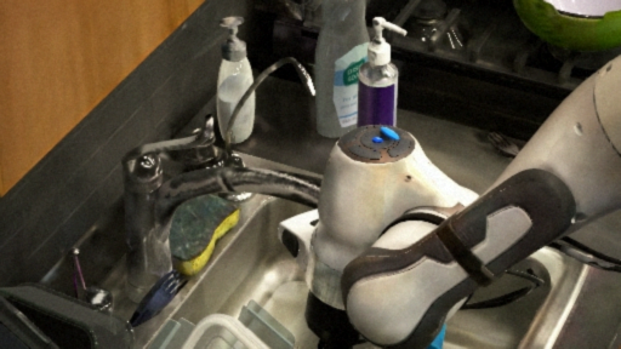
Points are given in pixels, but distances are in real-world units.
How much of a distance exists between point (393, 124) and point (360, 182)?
513mm

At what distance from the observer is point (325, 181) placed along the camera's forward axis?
1505 millimetres

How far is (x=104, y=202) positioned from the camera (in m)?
1.94

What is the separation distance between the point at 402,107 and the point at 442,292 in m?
0.78

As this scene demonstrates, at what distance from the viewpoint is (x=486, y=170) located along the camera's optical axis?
202.5 cm

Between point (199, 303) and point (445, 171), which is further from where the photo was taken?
point (445, 171)

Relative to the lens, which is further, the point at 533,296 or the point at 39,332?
the point at 533,296

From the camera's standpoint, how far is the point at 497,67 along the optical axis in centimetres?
205.1

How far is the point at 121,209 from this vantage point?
195.4 cm

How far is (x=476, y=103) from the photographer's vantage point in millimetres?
2082

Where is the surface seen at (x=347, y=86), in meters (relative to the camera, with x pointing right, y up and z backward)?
(0.046, 0.109, -2.030)

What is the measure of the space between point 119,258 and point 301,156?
0.957ft

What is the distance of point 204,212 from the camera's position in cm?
190.0

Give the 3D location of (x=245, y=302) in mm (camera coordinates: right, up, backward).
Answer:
(-79, -156, -1993)

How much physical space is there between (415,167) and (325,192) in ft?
0.30

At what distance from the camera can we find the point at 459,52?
2.08 m

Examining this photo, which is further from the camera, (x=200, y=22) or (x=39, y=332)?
(x=200, y=22)
